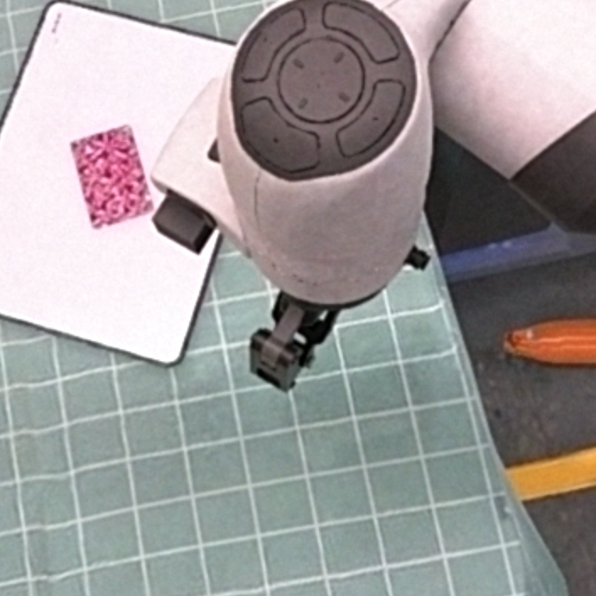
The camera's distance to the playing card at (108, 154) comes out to 1108 millimetres.
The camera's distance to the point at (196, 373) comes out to 1068 millimetres.
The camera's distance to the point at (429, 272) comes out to 1080 millimetres.
